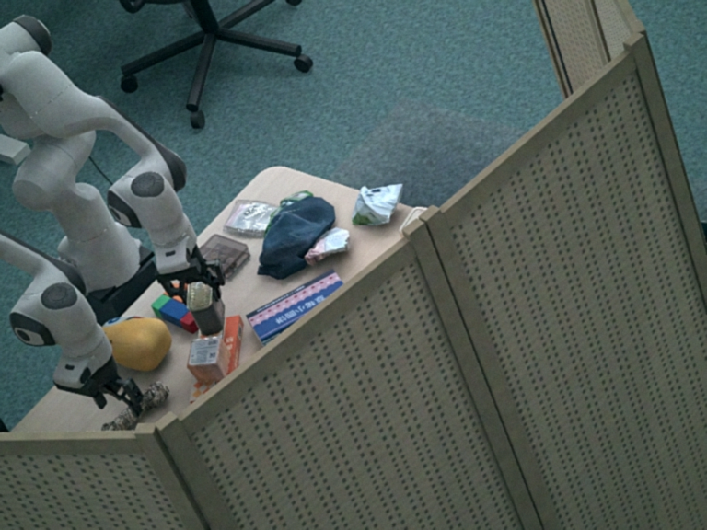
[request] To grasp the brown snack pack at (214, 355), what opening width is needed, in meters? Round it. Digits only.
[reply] 0.1
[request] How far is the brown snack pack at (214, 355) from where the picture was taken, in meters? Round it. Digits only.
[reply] 4.4
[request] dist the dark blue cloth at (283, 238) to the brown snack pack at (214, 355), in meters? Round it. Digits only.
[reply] 0.4
